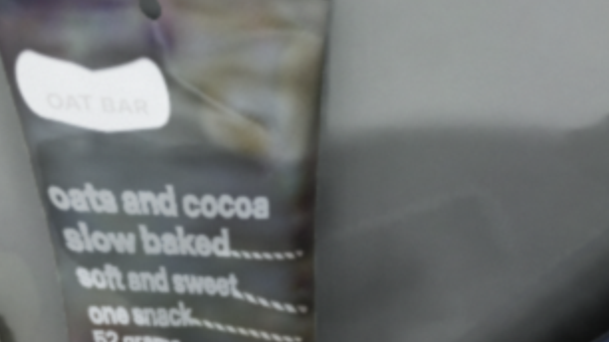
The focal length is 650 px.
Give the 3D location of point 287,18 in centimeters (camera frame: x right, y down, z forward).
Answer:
(-0.3, -2.8, 11.7)

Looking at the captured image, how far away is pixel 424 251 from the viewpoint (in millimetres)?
156

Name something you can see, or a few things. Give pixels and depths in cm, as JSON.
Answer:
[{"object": "snack bar", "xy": [184, 225], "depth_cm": 13.7}]

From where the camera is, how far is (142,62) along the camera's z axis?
12.0 centimetres

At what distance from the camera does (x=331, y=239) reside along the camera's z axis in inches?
6.12

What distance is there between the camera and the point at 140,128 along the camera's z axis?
12.5 cm

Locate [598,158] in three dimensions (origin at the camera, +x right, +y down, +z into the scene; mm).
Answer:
(63, -3, 139)

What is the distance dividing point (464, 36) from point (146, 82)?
62mm

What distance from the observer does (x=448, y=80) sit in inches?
5.18

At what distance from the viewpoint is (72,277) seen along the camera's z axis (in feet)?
0.483

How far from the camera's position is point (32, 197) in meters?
0.154

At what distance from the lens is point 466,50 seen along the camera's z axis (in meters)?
0.128

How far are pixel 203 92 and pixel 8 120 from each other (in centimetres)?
5.1

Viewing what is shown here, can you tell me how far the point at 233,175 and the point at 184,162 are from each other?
10 mm

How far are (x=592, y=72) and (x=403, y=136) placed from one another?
0.040m
